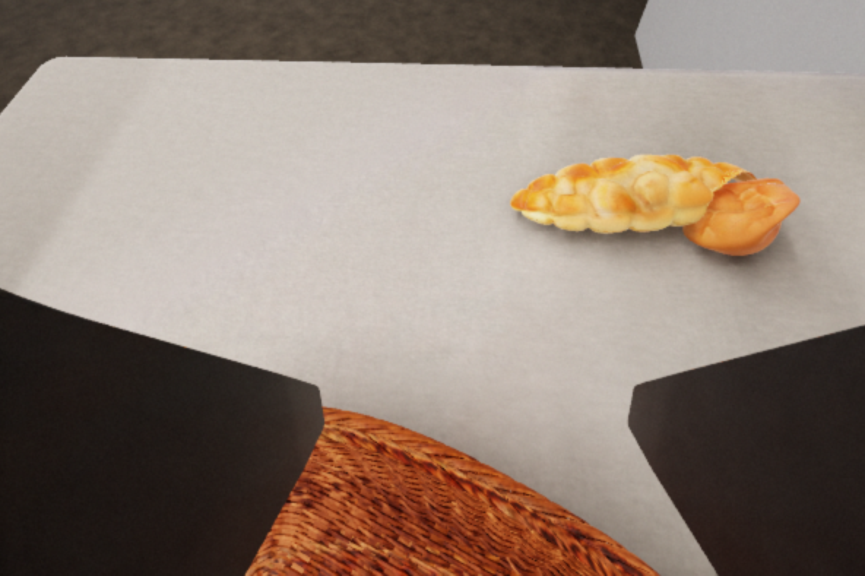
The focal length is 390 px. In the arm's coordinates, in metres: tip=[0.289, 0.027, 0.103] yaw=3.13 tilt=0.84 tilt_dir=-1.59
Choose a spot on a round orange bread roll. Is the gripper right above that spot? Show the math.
Round orange bread roll: pixel (734, 205)
Where the gripper would land: (467, 452)
Error right in the image ~ 0.207 m
Error up in the image ~ 0.175 m
Image right, in the arm's axes = (cos(yaw), sin(yaw)) = (cos(3.13), sin(3.13)) = (-1.000, 0.012)
Image up, in the arm's axes = (-sin(yaw), cos(yaw)) = (-0.012, -1.000)
Move = error right * image right + error up * image up = 0.207 * (-1.000, 0.012) + 0.175 * (-0.012, -1.000) = (-0.209, -0.173) m
Target = tip + move = (0.289, 0.027) + (-0.209, -0.173) = (0.080, -0.146) m
Distance to move = sqrt((-0.209)**2 + (-0.173)**2) = 0.271 m
Lined up (within 0.02 m)? 0.271 >= 0.02, so no
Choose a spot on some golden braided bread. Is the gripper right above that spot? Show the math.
Golden braided bread: pixel (579, 206)
Where the gripper would land: (467, 452)
Error right in the image ~ 0.086 m
Error up in the image ~ 0.174 m
Image right, in the arm's axes = (cos(yaw), sin(yaw)) = (cos(3.13), sin(3.13)) = (-1.000, 0.012)
Image up, in the arm's axes = (-sin(yaw), cos(yaw)) = (-0.012, -1.000)
Move = error right * image right + error up * image up = 0.086 * (-1.000, 0.012) + 0.174 * (-0.012, -1.000) = (-0.088, -0.173) m
Target = tip + move = (0.289, 0.027) + (-0.088, -0.173) = (0.201, -0.146) m
Distance to move = sqrt((-0.088)**2 + (-0.173)**2) = 0.194 m
Lined up (within 0.02 m)? 0.194 >= 0.02, so no
